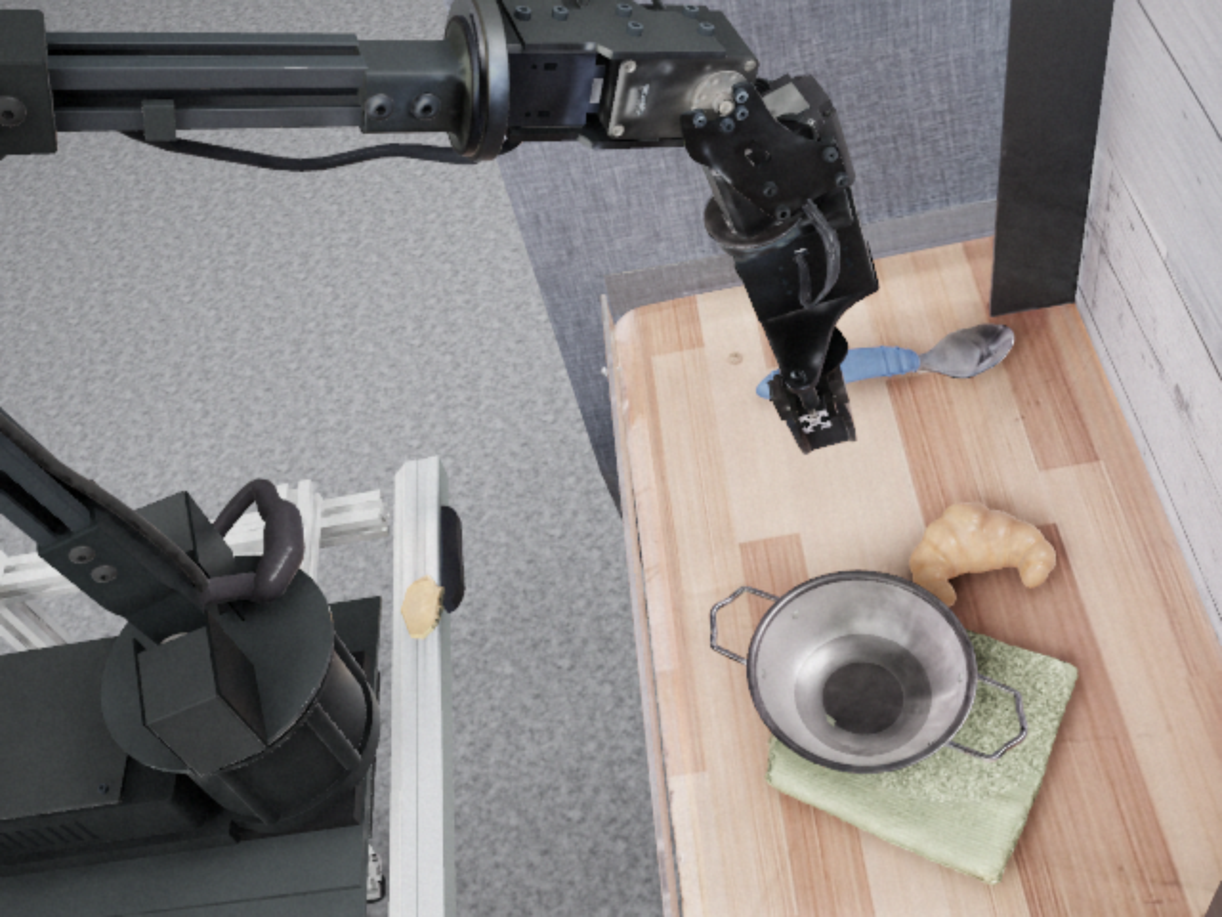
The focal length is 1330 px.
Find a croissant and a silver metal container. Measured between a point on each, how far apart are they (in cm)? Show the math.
Croissant: at (1020, 547), depth ~ 61.7 cm
Silver metal container: at (797, 667), depth ~ 60.3 cm
Difference in the image plane ~ 11.8 cm
Depth difference = 61.7 - 60.3 = 1.4 cm
Distance = sqrt(difference in the image plane**2 + depth difference**2) = sqrt(11.8**2 + 1.4**2) = 11.9 cm
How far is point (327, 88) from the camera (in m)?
0.389
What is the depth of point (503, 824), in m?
1.245
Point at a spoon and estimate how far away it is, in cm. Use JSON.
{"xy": [976, 360], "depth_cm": 70.3}
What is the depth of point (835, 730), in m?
0.587
